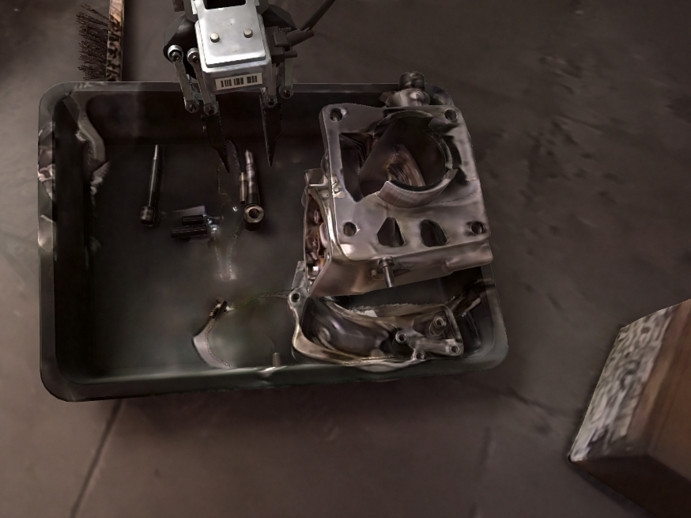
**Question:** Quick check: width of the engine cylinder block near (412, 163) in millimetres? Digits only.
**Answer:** 137

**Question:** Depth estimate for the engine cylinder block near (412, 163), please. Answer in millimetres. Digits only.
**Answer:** 533

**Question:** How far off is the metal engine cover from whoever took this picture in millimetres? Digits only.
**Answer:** 560

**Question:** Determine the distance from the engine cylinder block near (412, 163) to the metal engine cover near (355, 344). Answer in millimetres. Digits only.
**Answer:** 157

